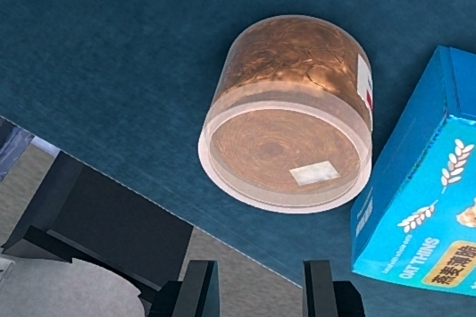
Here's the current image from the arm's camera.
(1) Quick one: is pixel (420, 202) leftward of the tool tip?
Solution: No.
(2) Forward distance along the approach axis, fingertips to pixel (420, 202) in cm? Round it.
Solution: The approach depth from the fingertips to pixel (420, 202) is about 13 cm.
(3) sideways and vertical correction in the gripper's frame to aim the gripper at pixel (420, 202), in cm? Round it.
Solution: The sideways and vertical offset from the gripper's axis to pixel (420, 202) is 8 cm right and 5 cm down.
